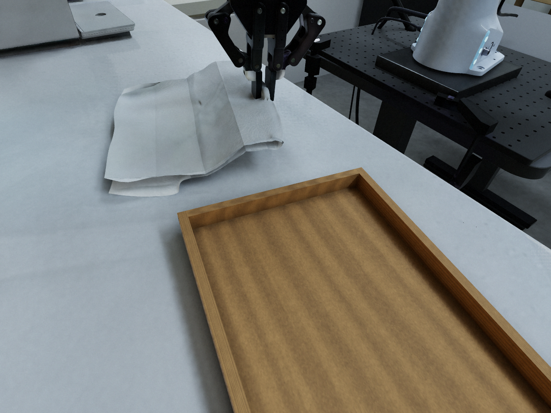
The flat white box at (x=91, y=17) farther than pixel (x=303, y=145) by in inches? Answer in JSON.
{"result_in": 9.4}
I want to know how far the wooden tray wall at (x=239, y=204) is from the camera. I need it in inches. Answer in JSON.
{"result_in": 11.9}
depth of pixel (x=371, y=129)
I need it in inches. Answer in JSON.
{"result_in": 81.5}
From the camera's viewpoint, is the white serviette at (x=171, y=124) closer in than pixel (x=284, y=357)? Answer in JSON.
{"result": false}
